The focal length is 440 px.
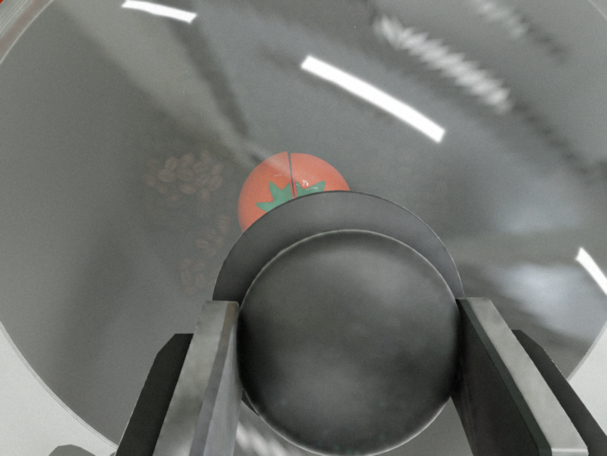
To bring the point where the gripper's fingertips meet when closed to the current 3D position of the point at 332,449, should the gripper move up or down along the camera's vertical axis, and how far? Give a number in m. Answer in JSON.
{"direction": "down", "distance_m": 0.021}

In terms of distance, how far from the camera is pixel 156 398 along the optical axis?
69mm

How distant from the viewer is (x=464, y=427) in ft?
0.27

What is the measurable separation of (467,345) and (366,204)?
38 millimetres

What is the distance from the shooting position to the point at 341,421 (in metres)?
0.08

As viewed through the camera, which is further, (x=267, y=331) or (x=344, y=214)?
(x=344, y=214)

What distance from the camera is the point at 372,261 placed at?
0.08 metres

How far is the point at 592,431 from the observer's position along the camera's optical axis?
0.208 feet

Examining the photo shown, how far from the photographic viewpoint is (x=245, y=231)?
0.10 metres

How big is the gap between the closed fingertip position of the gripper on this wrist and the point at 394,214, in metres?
0.03

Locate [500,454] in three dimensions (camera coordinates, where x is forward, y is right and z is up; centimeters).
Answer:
(6.8, 3.1, -3.5)

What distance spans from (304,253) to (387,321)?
0.063ft

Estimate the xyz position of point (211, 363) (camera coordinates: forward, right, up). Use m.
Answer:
(0.070, -0.015, -0.022)

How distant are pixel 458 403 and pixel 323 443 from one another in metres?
0.03

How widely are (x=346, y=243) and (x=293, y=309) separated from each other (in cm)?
1.5

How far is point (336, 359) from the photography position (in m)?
0.08

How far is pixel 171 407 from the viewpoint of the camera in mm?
62

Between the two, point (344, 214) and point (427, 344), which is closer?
point (427, 344)

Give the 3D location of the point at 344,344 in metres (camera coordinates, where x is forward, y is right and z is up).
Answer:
(0.077, 0.007, -0.021)

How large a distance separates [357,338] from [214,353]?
25mm

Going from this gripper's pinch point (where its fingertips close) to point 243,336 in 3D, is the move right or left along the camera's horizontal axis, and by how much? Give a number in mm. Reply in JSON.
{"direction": "left", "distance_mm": 20}

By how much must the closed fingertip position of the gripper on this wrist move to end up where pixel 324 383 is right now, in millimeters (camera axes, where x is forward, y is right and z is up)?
(-17, -5, -7)

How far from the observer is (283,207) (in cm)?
10.1
